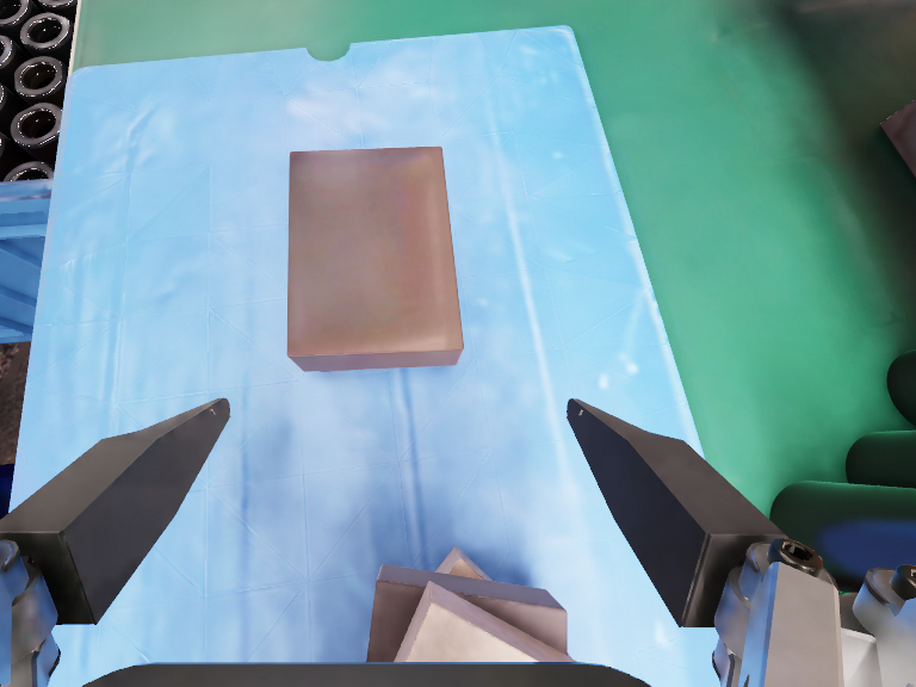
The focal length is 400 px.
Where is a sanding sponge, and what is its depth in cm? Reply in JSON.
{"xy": [344, 283], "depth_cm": 17.9}
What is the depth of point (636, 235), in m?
0.250
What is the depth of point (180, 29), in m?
0.296
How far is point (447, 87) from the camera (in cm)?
27.7
